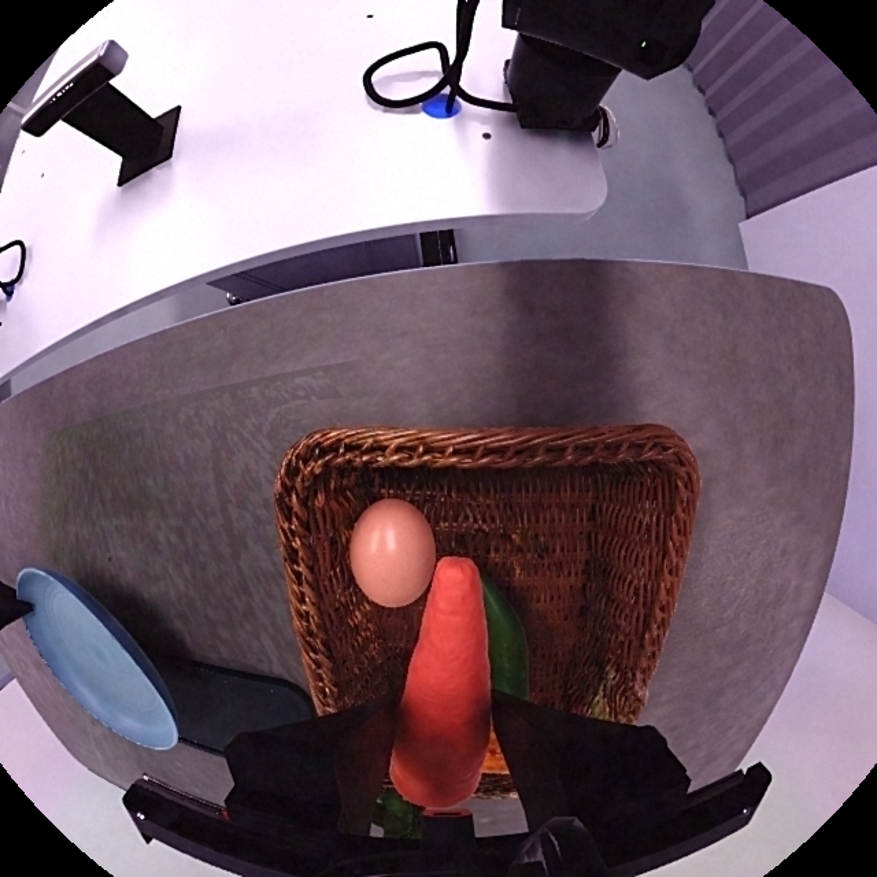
For alignment with the egg at pixel column 403, row 540, what lateral step should the arm take? Use cm.
Just about 1.8 centimetres left.
How far does the arm still need to advance before the fingertips are even with the egg at pixel column 403, row 540? Use cm.
About 2.8 centimetres, forward only.
Find the gripper-frame vertical offset from the pointing axis to the egg at pixel column 403, row 540. Use cm.
You need 6.8 centimetres up.
How far to the side of the end effector does the blue plate at pixel column 97, row 640 lie? Use cm.
Maybe 29.6 centimetres left.
